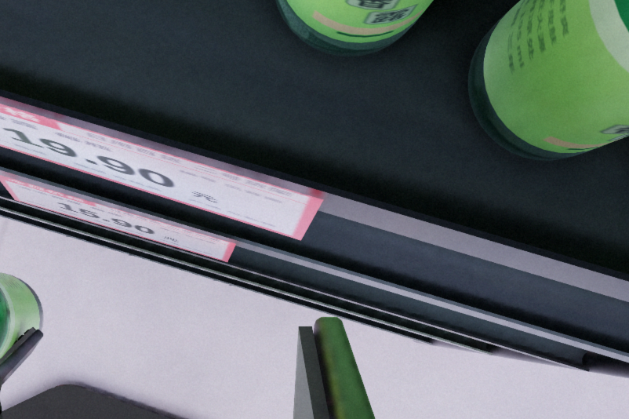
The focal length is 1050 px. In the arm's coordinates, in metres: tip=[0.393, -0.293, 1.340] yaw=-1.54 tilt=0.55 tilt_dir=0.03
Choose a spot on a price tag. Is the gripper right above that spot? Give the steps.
Price tag: at (216, 191)
Going straight down, the gripper lands at: (184, 313)
Error right in the picture ≈ 0.016 m
Error up in the picture ≈ 0.051 m
Picture right, in the arm's axes = (cos(yaw), sin(yaw)) = (cos(-1.54), sin(-1.54)) = (0.031, -1.000)
Picture up, in the arm's axes = (-sin(yaw), cos(yaw)) = (1.000, 0.031)
Move = error right · picture right + error up · picture up = 0.016 · (0.031, -1.000) + 0.051 · (1.000, 0.031) = (0.051, -0.014) m
Target = tip + move = (0.393, -0.293) + (0.051, -0.014) = (0.444, -0.307) m
Distance to move = √(0.051² + (-0.014)²) = 0.053 m
Lined up (within 0.02 m)? 0.053 ≥ 0.02, so no
